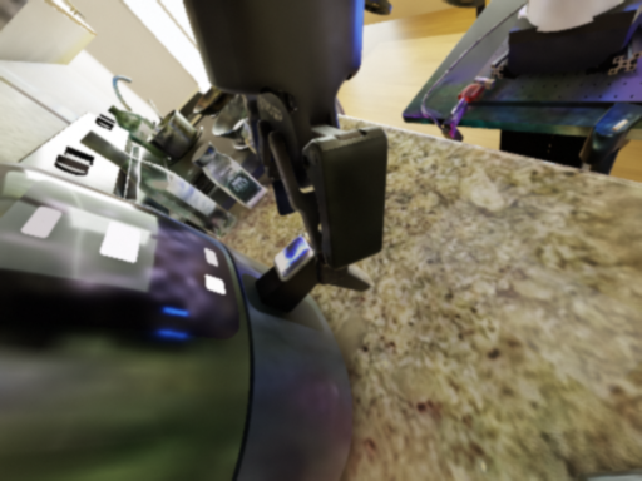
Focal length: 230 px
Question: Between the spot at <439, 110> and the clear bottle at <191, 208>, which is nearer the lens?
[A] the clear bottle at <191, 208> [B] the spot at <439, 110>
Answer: A

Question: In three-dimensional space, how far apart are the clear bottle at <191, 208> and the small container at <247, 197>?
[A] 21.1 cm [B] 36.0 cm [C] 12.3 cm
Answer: C

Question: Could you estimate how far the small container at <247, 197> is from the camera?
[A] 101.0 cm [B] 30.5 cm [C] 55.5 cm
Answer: C

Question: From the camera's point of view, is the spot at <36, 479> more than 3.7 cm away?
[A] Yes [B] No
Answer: A

